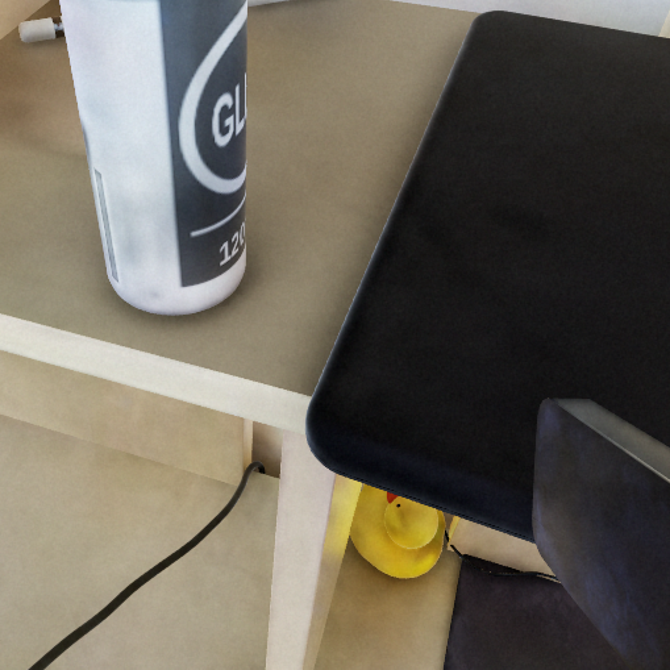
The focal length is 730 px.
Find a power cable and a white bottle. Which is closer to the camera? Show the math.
Power cable: at (174, 556), depth ≈ 53.4 cm
White bottle: at (129, 79), depth ≈ 15.8 cm
Comparison: 15.8 < 53.4
Closer to the camera: white bottle
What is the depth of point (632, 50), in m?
0.302
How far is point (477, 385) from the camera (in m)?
0.179
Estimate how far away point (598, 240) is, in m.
0.218
